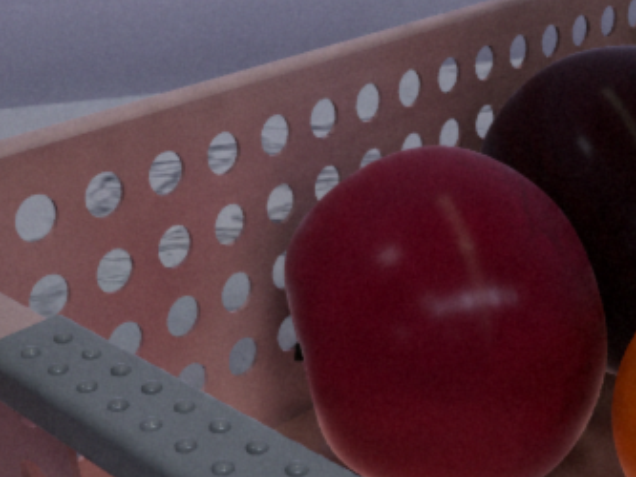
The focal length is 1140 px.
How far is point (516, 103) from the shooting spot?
0.900ft

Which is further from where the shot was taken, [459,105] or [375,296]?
[459,105]

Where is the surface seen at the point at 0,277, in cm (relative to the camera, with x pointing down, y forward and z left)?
(0.7, 20.2, 5.6)

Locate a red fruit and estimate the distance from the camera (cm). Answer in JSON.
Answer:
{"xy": [407, 313], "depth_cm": 20.6}

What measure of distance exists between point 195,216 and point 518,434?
0.253ft

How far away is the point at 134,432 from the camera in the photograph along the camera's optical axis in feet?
0.375

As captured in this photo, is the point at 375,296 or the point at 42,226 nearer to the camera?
the point at 375,296

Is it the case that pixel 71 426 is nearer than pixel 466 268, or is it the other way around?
pixel 71 426

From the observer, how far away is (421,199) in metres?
0.216

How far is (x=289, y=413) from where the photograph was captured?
26.6 cm

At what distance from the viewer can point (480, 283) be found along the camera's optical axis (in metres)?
0.205

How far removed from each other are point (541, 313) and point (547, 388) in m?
0.014

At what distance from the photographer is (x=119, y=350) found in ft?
0.425

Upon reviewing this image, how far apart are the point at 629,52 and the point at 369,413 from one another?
116mm

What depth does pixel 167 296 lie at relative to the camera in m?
0.231

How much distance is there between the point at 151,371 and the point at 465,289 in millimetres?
92

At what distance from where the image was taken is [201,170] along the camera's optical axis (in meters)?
0.230

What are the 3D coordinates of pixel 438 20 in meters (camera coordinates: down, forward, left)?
(-0.053, 0.276, -0.029)
